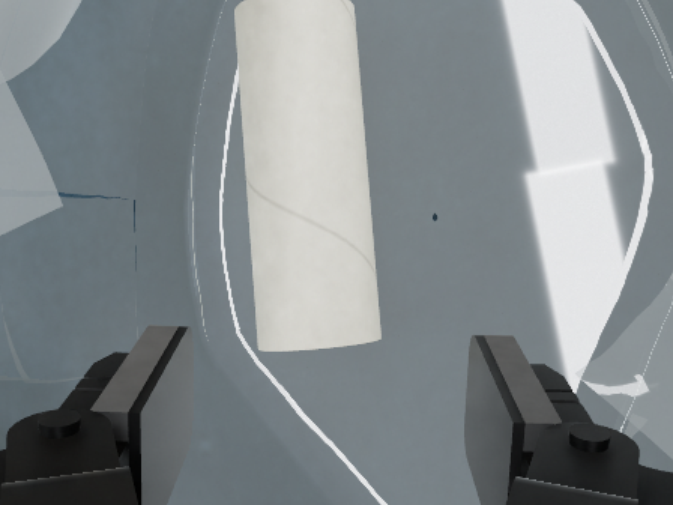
When the surface at (x=170, y=328) and the white cardboard tube at (x=281, y=33) are compared by camera distance, the farther is the white cardboard tube at (x=281, y=33).
The surface at (x=547, y=391) lies at roughly 14.0 cm from the camera.
The estimated distance from the surface at (x=594, y=447) to the white cardboard tube at (x=281, y=33) is 19.1 cm.
The additional distance from the camera to the surface at (x=470, y=367), beyond the surface at (x=147, y=483), is 2.8 cm.
In this photo, of the surface at (x=594, y=447) and the surface at (x=260, y=344), the one closer to the camera is the surface at (x=594, y=447).
From the lens, the surface at (x=278, y=259) is about 27.1 cm away.
distance from the surface at (x=170, y=328) to the surface at (x=278, y=259) is roughly 12.2 cm
